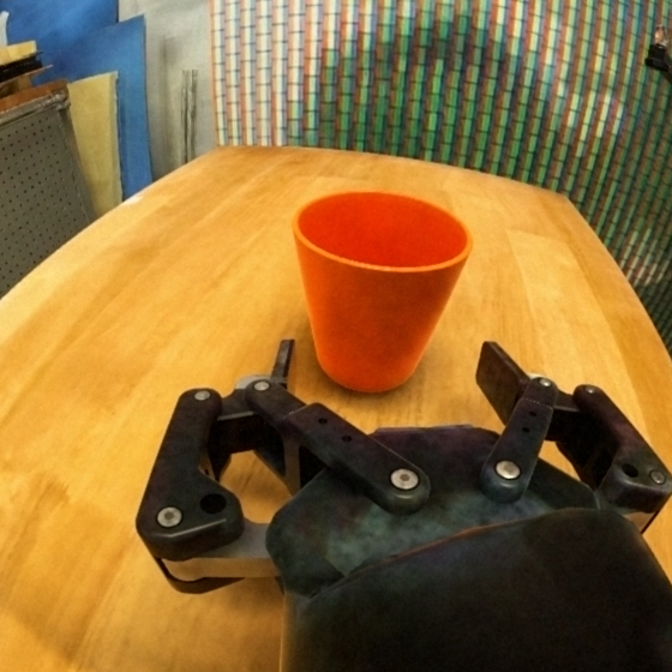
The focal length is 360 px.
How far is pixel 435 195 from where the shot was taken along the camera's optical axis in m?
0.40

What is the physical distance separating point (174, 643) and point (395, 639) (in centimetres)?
12.3

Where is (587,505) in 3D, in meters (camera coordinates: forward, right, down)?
(0.067, 0.062, 0.041)

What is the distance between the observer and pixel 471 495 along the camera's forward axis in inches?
2.92

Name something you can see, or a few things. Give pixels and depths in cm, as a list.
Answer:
- orange cup [409, 246]: 18.7 cm

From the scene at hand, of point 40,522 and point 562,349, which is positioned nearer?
point 40,522

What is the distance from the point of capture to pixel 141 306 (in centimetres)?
23.4

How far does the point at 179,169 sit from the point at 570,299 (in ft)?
1.74

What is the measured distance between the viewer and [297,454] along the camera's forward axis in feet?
0.31

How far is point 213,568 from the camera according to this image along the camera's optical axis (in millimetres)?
66

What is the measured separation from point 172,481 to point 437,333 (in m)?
0.18

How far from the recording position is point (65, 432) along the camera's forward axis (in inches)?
6.11

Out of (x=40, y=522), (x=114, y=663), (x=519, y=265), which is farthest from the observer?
(x=519, y=265)

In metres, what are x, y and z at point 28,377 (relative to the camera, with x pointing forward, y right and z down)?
(0.180, -0.205, 0.027)

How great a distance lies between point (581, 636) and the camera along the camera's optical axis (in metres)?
0.02

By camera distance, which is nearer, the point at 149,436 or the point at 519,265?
the point at 149,436

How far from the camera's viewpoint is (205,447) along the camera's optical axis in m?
0.09

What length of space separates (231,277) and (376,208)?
0.13 m
